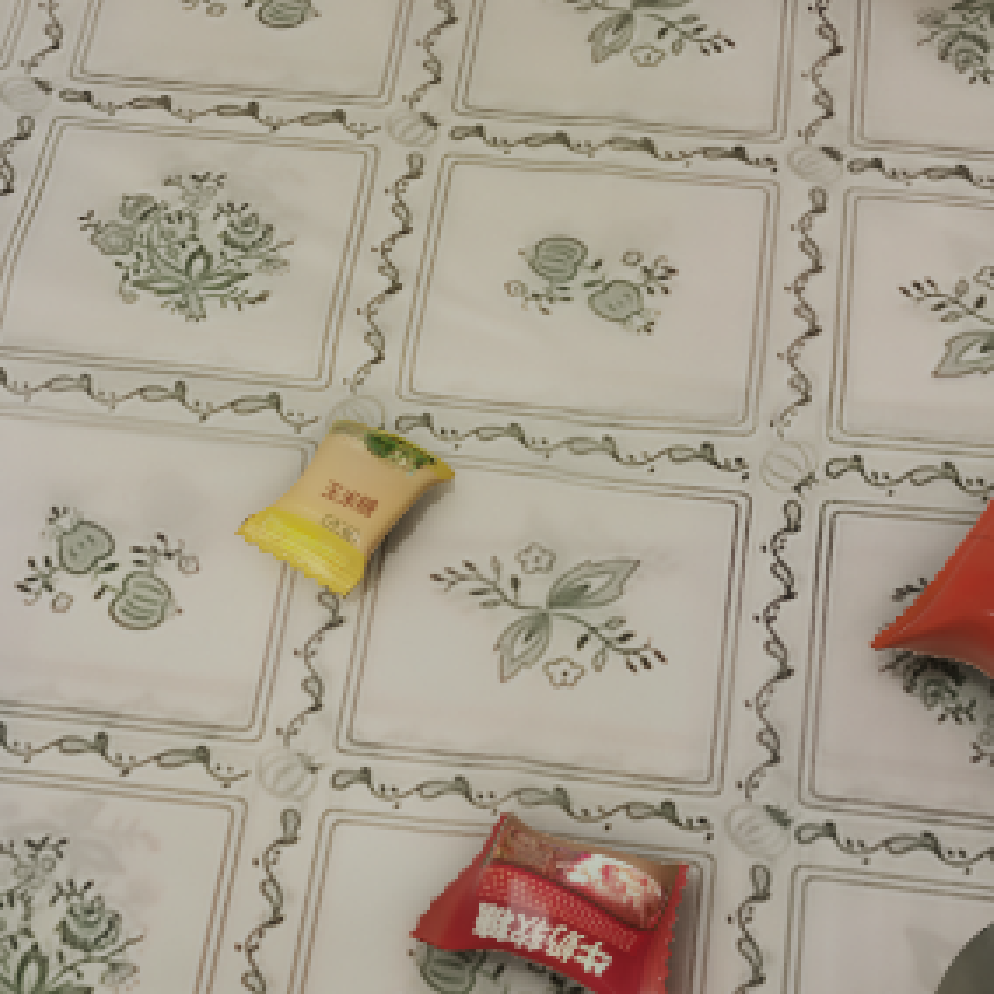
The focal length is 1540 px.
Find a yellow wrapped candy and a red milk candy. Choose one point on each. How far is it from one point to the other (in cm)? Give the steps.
Yellow wrapped candy: at (327, 526), depth ≈ 34.7 cm
Red milk candy: at (558, 911), depth ≈ 30.5 cm
Difference across the image ≈ 9.6 cm
Depth difference = 34.7 − 30.5 = 4.2 cm
Straight-line distance = √(difference across the image² + depth difference²) = √(9.6² + 4.2²) = 10.5 cm
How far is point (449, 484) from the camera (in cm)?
35.8
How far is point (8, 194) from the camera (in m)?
0.39
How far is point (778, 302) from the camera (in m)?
0.37
